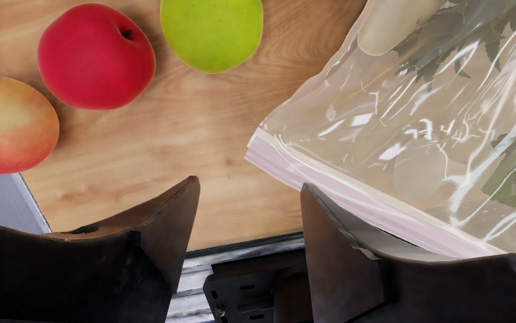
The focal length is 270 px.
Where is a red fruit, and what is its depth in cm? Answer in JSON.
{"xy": [91, 68], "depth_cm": 17.5}
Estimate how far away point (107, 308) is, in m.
0.07
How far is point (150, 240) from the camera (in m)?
0.08
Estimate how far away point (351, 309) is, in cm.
7.6
